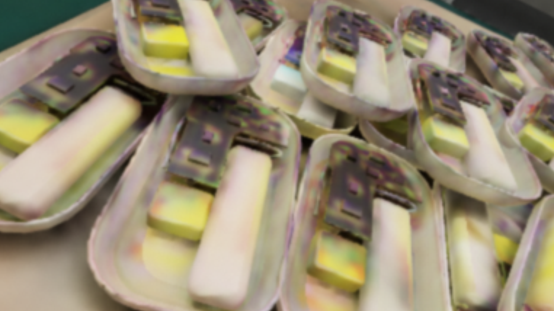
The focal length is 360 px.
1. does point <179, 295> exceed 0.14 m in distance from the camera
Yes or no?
no
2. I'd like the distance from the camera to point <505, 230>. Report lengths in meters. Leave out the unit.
0.158
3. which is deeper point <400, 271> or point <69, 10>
point <69, 10>
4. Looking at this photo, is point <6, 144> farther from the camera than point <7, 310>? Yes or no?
yes
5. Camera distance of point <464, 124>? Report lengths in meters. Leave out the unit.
0.164
